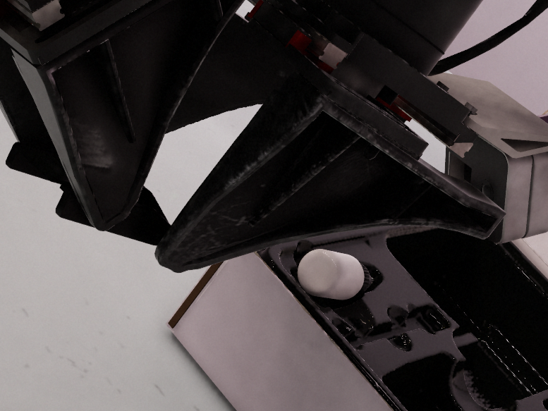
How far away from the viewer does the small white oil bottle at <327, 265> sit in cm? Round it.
74 cm.
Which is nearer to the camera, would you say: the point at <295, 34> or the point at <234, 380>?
The point at <295, 34>.
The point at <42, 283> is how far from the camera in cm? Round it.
73 cm.
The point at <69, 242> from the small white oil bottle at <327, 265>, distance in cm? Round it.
12 cm.
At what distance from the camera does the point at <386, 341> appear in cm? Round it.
75 cm.
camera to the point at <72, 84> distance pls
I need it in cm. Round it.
55 cm.
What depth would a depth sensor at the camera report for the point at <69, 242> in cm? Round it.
77 cm.
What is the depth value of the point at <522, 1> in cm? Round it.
122 cm.
